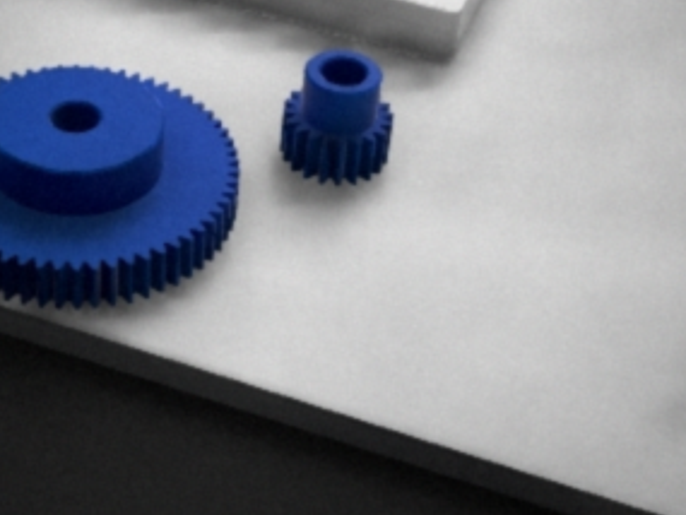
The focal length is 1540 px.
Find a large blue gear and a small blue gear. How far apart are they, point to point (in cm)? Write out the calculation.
Large blue gear: pixel (54, 200), depth ≈ 28.0 cm
Small blue gear: pixel (335, 99), depth ≈ 30.3 cm
Offset in the image plane ≈ 5.5 cm
Depth offset = 30.3 - 28.0 = 2.3 cm
Distance = sqrt(offset in the image plane^2 + depth offset^2) = sqrt(5.5^2 + 2.3^2) = 6.0 cm
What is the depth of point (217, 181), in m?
0.29
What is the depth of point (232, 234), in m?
0.30
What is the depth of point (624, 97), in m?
0.35
